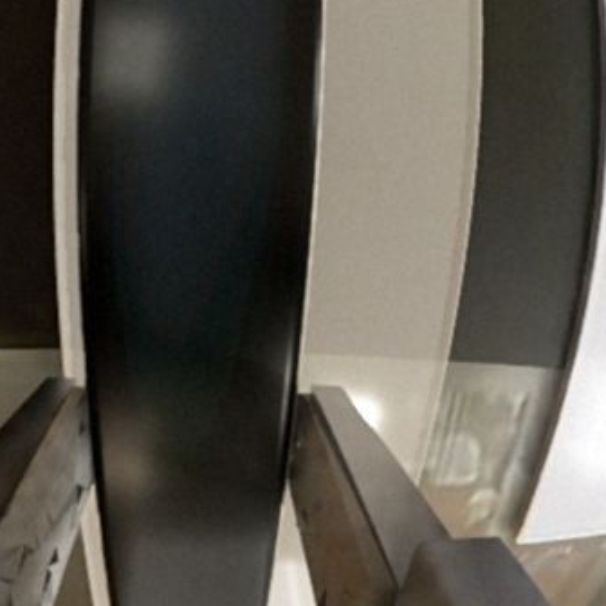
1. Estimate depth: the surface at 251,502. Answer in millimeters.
65 mm
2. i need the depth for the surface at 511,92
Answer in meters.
0.085 m
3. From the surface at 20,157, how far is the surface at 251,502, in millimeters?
65 mm
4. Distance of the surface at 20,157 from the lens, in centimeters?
7.3 cm
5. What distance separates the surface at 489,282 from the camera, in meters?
0.092 m
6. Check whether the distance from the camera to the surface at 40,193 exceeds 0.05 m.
yes
